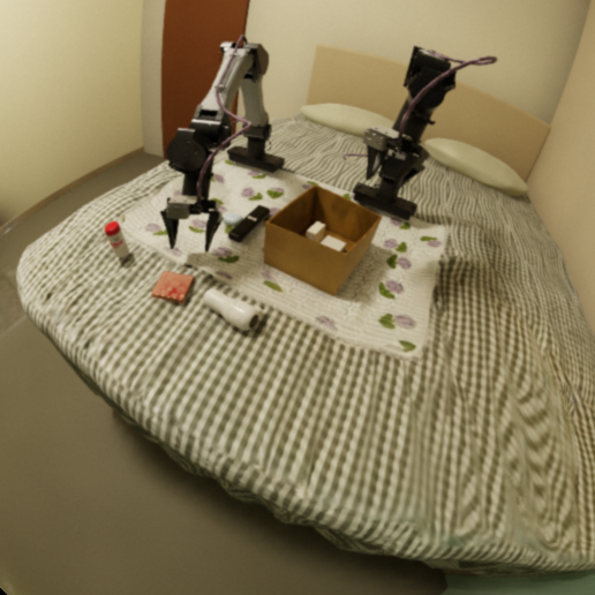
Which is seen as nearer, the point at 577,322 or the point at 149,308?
the point at 149,308

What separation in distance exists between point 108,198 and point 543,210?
188.7cm

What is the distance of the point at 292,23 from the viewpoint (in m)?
1.455

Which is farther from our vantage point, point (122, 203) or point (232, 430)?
point (122, 203)

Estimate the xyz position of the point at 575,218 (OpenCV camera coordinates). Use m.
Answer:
(1.165, -0.310, 0.864)

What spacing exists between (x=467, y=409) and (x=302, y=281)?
42.5 centimetres

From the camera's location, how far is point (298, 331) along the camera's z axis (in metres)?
0.544

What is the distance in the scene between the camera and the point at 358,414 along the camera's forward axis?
438 millimetres

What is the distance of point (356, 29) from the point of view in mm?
1347

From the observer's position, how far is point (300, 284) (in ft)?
2.149

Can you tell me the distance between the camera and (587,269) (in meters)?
0.737

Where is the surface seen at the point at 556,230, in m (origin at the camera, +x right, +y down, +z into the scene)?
(1.190, -0.291, 1.019)

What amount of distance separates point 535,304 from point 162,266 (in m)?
0.891

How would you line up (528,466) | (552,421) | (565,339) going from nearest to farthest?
1. (528,466)
2. (552,421)
3. (565,339)

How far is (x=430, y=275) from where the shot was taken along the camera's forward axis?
689 mm

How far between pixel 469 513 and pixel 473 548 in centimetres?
6.1

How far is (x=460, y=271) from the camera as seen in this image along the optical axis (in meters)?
0.665
